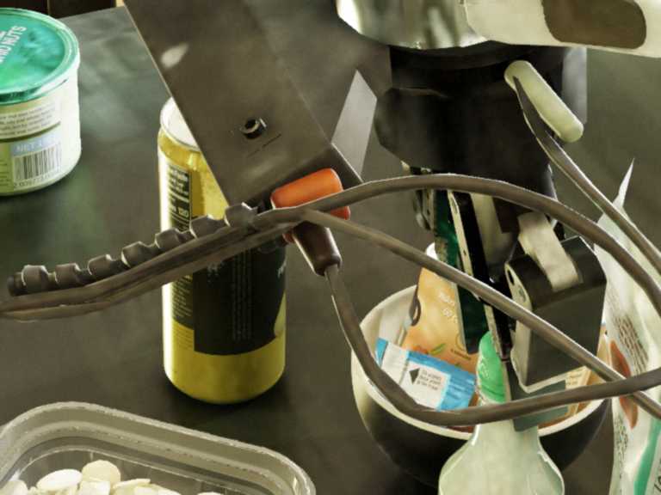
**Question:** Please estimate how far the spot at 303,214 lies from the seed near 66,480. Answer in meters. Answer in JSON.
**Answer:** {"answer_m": 0.33}

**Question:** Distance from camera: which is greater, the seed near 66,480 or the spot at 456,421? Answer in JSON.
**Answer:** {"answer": "seed near 66,480"}

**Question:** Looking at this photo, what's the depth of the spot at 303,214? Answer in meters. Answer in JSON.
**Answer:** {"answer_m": 0.64}

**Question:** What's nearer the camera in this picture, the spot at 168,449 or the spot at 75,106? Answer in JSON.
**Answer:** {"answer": "spot at 168,449"}

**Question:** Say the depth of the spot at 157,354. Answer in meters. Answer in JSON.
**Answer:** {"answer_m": 1.09}

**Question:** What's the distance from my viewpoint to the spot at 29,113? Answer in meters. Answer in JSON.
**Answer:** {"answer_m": 1.17}

